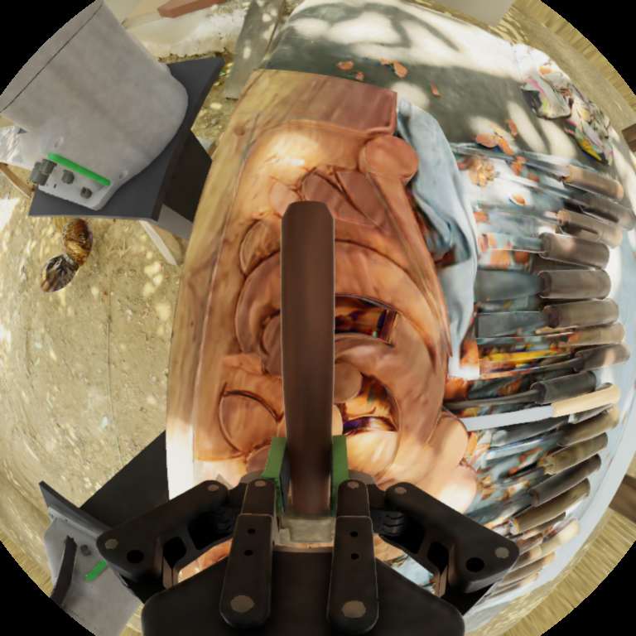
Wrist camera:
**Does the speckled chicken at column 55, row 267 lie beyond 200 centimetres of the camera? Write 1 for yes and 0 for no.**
0

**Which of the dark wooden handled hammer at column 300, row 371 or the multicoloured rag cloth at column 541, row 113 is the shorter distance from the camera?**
The dark wooden handled hammer

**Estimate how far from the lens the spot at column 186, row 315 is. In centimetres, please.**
Approximately 16.5 centimetres

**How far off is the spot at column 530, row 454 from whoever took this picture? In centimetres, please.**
Approximately 21.5 centimetres

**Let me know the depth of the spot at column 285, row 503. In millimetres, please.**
Approximately 101 millimetres

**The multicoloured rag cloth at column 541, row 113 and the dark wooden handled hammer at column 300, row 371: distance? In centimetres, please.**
Approximately 41.5 centimetres

